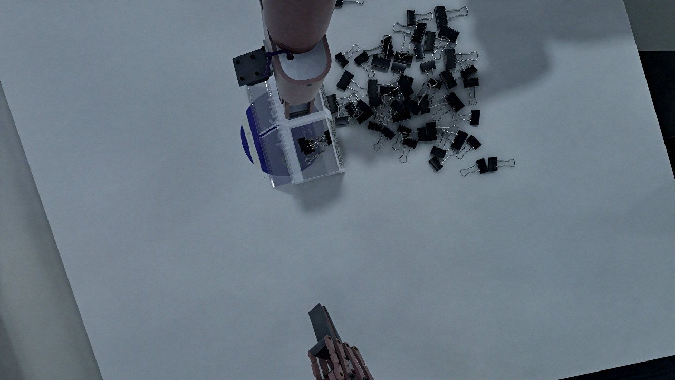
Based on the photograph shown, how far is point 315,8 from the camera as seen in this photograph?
21.9 centimetres

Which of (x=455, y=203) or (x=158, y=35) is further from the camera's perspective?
(x=158, y=35)

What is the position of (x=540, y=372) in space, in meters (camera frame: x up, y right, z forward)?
(-0.258, 0.287, 0.541)

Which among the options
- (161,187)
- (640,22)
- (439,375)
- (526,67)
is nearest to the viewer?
(526,67)

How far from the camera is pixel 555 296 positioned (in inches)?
20.89

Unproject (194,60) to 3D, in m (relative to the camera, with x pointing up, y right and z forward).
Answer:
(0.194, -0.214, 0.575)

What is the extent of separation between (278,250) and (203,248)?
0.121m

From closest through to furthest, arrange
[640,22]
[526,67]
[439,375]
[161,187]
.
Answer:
[526,67]
[439,375]
[161,187]
[640,22]

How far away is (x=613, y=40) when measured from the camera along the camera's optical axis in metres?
0.496

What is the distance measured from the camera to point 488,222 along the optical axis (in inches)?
21.07

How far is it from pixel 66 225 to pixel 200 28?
1.267ft

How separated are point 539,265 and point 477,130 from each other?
20.5cm

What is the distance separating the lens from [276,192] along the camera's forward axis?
1.883 feet

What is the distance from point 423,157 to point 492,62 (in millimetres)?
156

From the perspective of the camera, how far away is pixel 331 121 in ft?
1.752

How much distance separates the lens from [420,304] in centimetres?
55.7

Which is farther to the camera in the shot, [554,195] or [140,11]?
[140,11]

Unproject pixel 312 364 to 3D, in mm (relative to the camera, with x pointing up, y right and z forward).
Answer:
(-195, -27, 430)

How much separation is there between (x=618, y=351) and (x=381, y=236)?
0.358 metres

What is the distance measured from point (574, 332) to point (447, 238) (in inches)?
8.44

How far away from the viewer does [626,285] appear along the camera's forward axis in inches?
20.35

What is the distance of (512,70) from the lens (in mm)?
515
